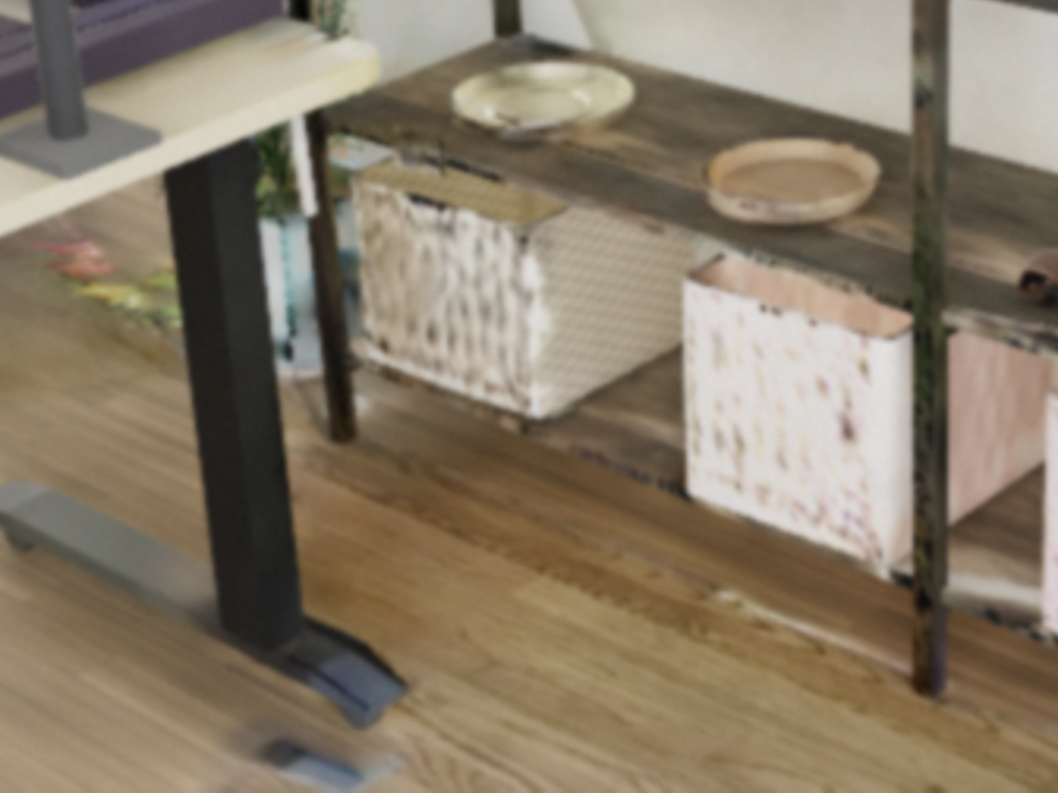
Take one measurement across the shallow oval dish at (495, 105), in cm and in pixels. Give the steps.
Actual span ≈ 19.9 cm
Edge pixels: (451, 102), (628, 102)
Apparent span = 628 - 451 = 177 px
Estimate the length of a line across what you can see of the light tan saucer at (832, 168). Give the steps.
Actual span ≈ 17.6 cm
Edge pixels: (702, 180), (878, 180)
Apparent span = 878 - 702 = 176 px
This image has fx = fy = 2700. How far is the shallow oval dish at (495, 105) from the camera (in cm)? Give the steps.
Distance from the camera = focal length · actual span / apparent span = 2700 · 19.9 / 177 = 303.6 cm
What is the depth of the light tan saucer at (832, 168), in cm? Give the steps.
Distance from the camera = focal length · actual span / apparent span = 2700 · 17.6 / 176 = 270.0 cm
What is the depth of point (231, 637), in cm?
273.9
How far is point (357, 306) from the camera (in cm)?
341.2
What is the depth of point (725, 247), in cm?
266.3
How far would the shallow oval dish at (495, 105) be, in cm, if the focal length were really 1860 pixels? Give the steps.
Distance from the camera = focal length · actual span / apparent span = 1860 · 19.9 / 177 = 209.1 cm
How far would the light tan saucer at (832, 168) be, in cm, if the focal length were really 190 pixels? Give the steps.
Distance from the camera = focal length · actual span / apparent span = 190 · 17.6 / 176 = 19.0 cm
